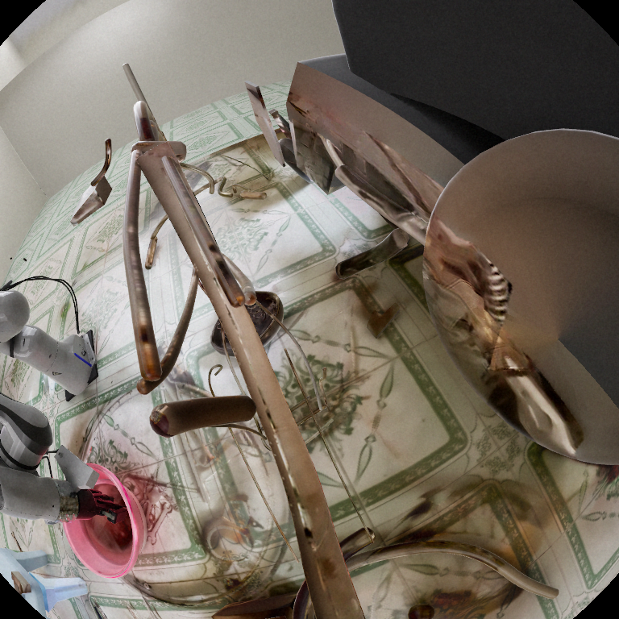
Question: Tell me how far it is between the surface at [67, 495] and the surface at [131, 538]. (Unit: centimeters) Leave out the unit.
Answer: 21.0

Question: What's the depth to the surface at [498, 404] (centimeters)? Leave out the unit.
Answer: 39.9

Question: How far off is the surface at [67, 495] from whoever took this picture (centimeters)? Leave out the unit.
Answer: 28.6

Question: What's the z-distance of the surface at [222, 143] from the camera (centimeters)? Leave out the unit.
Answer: 141.2

